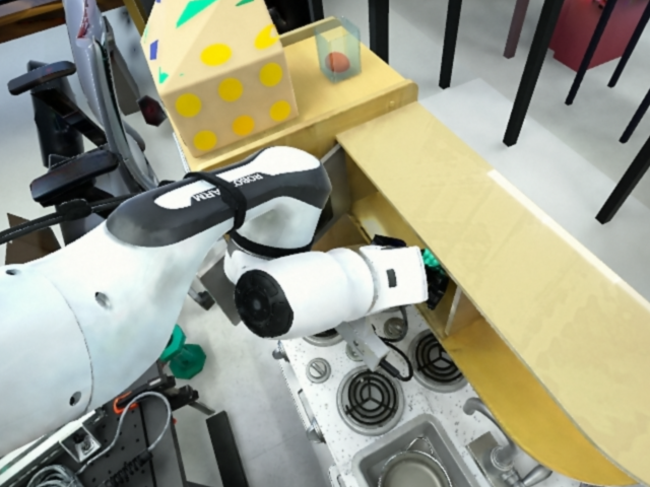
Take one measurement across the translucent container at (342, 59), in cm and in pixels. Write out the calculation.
Physical size ≈ 7.3 cm
Edges: (317, 53), (360, 46)
Apparent size = √((360 − 317)² + (53 − 46)²) = 44 px
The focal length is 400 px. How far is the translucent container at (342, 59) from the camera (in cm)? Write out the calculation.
Distance = focal length × physical size / apparent size = 400 × 7.3 / 44 = 66.4 cm
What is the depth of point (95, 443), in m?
0.659
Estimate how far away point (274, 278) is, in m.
0.370
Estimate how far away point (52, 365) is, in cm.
22.0
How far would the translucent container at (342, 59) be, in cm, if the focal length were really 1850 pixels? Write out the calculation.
Distance = focal length × physical size / apparent size = 1850 × 7.3 / 44 = 306.9 cm
